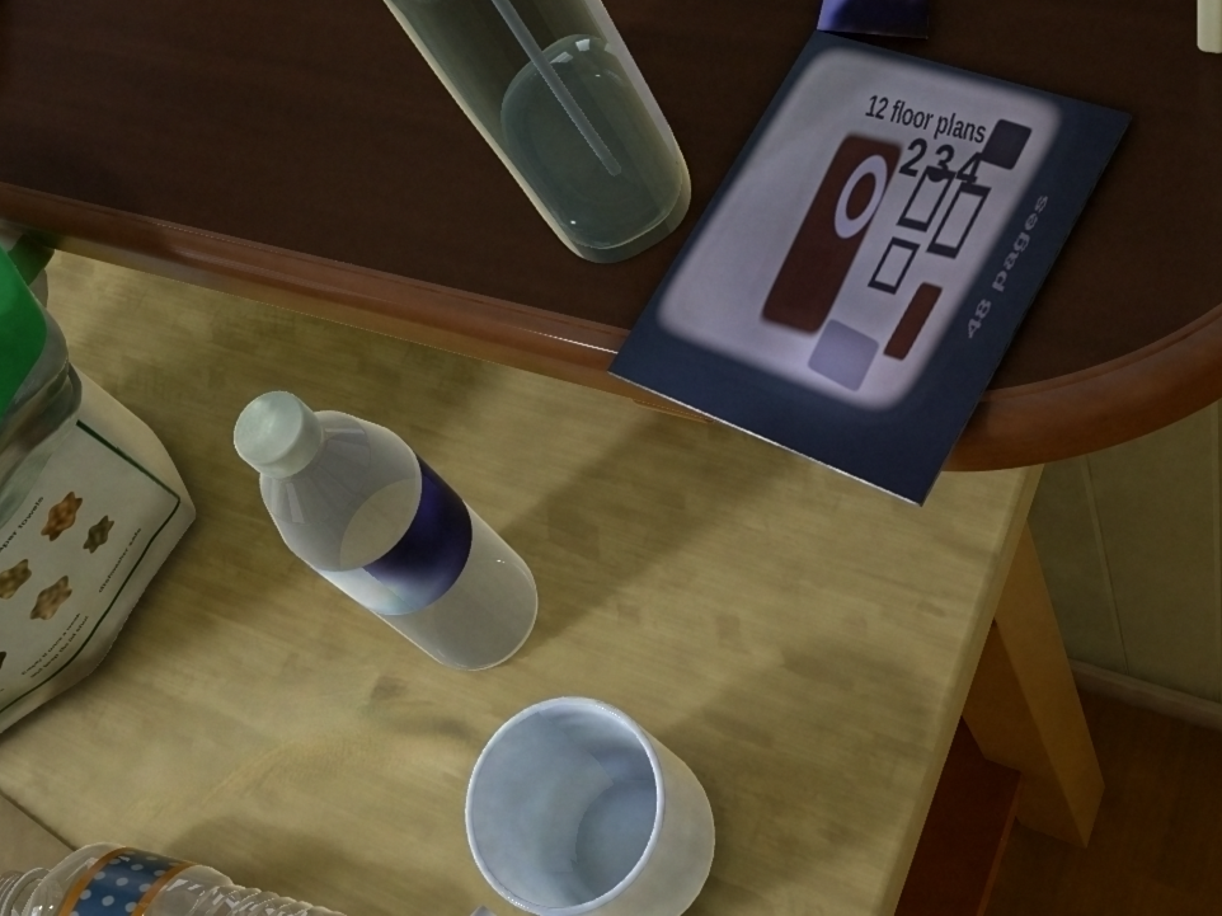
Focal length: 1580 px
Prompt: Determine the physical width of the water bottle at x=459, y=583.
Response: 61 millimeters

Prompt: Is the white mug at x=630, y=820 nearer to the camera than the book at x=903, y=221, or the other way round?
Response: the book

